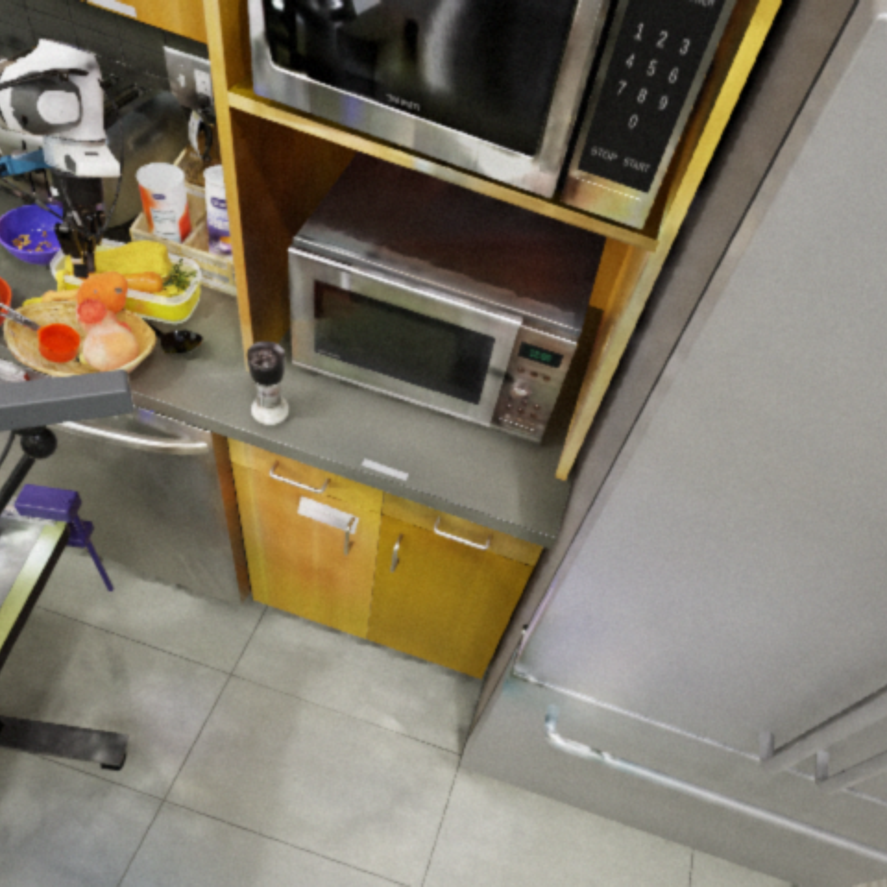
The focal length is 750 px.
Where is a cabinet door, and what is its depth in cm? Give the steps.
Pixel: (459, 584)
Edges: (375, 576), (508, 623)
Apparent span = sqrt((508 - 375)^2 + (623 - 576)^2) = 141 px
True span: about 29.7 cm
Distance from the camera = focal length * true span / apparent span = 750 * 29.7 / 141 = 158.0 cm
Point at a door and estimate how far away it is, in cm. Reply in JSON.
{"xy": [335, 588], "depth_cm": 169.1}
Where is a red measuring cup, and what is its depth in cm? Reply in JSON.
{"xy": [63, 339], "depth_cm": 128.2}
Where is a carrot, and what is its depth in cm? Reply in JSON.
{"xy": [152, 281], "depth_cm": 131.7}
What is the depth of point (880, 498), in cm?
73.1
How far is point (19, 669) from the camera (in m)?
1.77
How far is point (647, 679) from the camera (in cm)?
116.3
